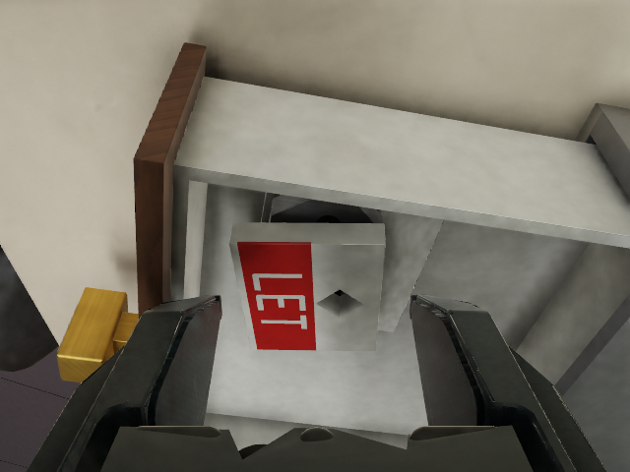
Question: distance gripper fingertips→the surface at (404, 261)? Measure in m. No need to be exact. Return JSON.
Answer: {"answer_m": 0.04}

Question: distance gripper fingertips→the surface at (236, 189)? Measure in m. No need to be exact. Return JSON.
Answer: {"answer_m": 0.04}

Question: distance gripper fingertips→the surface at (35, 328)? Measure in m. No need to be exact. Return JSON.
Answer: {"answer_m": 0.32}

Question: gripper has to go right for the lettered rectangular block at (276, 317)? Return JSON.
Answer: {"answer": false}

